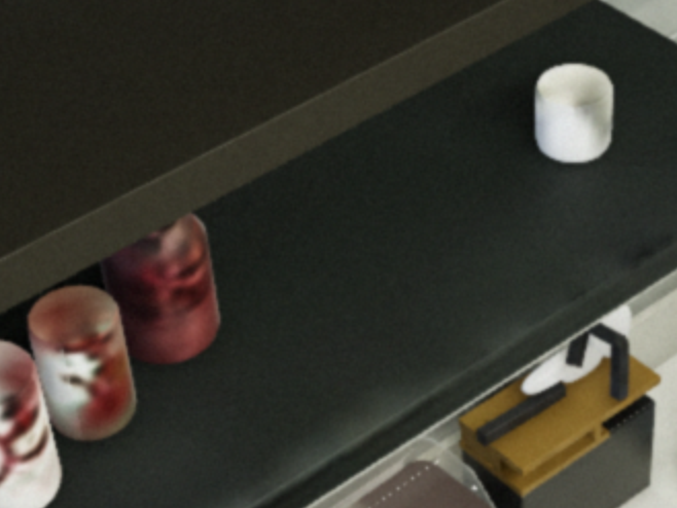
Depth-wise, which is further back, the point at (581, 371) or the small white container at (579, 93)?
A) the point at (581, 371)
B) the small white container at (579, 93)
A) the point at (581, 371)
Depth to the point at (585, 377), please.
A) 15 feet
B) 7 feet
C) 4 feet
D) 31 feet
B) 7 feet
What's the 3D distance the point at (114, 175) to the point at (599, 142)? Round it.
2 feet
